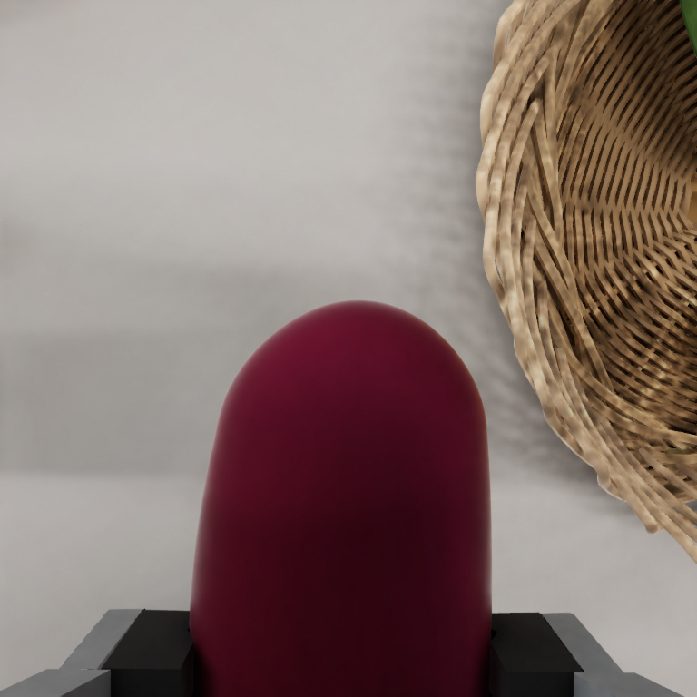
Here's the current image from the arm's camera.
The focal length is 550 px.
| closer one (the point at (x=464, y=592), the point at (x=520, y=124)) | The point at (x=464, y=592) |
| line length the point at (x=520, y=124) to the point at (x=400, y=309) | 11.2 cm |
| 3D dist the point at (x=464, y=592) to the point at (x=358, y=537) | 1.6 cm |
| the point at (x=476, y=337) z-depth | 18.6 cm |
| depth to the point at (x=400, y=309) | 8.0 cm |
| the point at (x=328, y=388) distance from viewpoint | 6.8 cm |
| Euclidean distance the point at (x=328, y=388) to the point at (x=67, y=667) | 4.5 cm |
